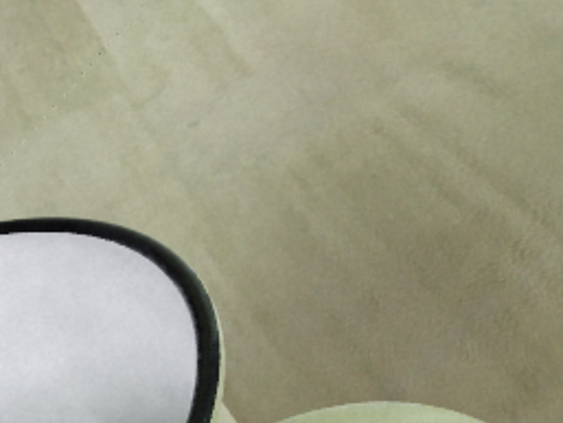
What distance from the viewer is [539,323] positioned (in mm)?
325

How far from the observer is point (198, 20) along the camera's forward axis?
1.785ft

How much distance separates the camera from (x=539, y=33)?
442mm

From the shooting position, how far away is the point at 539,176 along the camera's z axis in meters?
0.376

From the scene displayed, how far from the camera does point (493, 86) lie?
42.4 centimetres

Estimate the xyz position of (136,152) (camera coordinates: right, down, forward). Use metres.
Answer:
(-0.049, -0.020, 0.471)

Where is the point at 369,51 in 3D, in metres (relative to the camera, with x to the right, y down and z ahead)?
(0.031, -0.057, 0.473)

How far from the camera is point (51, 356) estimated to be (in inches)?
7.65

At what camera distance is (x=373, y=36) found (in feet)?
1.580

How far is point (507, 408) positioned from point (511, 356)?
18 mm

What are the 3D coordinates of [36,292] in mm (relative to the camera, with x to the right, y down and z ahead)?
(-33, 11, 189)

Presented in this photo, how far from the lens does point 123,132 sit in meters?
0.487

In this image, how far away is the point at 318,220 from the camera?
398 mm

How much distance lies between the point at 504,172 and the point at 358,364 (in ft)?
0.268
